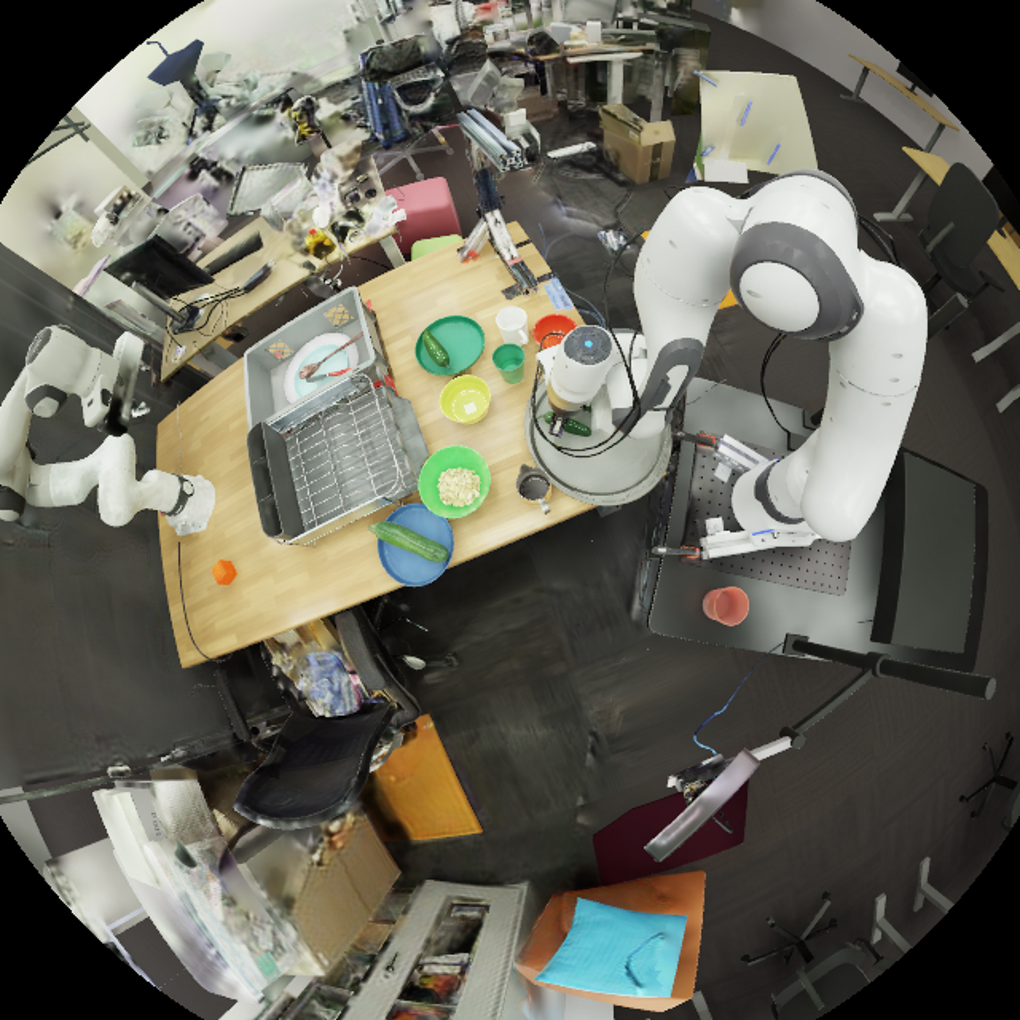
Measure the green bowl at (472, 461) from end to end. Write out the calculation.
Real span ~ 15.8 cm
Edge pixels: (455, 445), (455, 517)
Span in the image = 517 - 445 = 72 px
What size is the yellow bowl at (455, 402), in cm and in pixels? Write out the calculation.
Real span ~ 12.0 cm
Edge pixels: (439, 399), (490, 399)
Span in the image = 490 - 439 = 51 px
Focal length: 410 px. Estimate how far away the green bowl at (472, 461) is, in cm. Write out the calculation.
Distance = focal length * real span / span in the image = 410 * 15.8 / 72 = 90.0 cm
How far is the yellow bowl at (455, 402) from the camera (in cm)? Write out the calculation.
Distance = focal length * real span / span in the image = 410 * 12.0 / 51 = 96.5 cm
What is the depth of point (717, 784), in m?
0.360
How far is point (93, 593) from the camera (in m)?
0.736
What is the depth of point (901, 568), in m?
0.651
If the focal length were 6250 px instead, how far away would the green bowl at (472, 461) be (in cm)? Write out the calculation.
Distance = focal length * real span / span in the image = 6250 * 15.8 / 72 = 1371.5 cm
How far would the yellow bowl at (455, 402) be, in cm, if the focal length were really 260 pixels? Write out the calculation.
Distance = focal length * real span / span in the image = 260 * 12.0 / 51 = 61.2 cm
